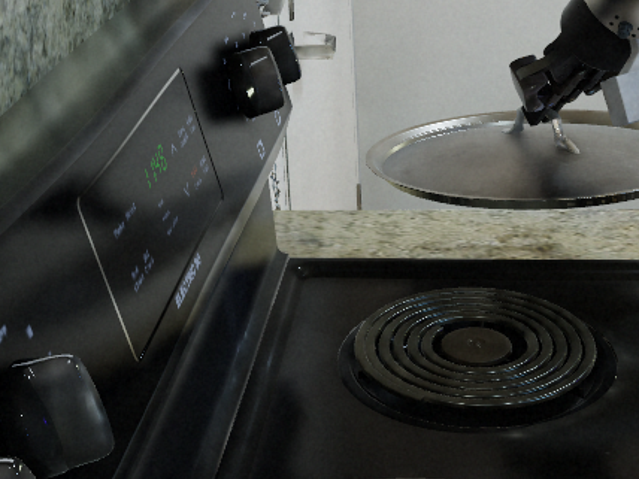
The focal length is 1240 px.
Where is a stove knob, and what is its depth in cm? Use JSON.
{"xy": [39, 399], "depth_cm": 49.0}
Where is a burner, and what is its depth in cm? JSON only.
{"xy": [424, 384], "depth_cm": 91.4}
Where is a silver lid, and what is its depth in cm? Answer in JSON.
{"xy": [418, 157], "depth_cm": 114.1}
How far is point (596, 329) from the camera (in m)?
1.01
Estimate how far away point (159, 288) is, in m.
0.69
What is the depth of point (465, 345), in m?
0.97
